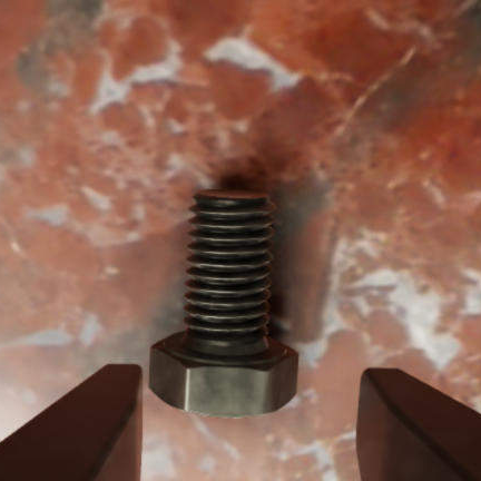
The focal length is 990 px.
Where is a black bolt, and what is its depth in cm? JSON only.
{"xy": [198, 375], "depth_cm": 14.9}
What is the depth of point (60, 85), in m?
0.156
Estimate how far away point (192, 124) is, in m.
0.158
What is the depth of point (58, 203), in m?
0.163
